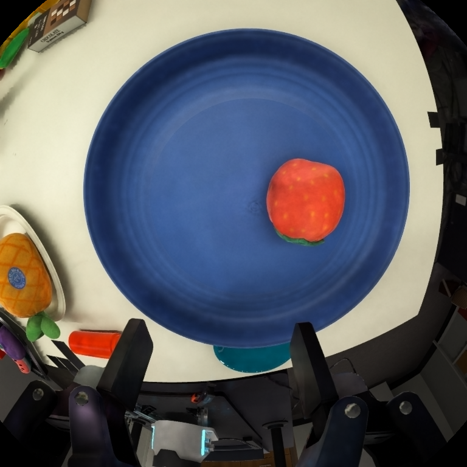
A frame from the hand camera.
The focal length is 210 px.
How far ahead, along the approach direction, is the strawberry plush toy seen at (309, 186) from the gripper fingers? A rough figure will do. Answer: 0.04m.
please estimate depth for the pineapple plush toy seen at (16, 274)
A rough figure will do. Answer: 0.12m.
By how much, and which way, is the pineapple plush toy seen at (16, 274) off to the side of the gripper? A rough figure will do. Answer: 0.21m to the left.
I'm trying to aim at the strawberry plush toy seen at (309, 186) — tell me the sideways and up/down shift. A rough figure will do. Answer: 0.05m to the right, 0.06m up.
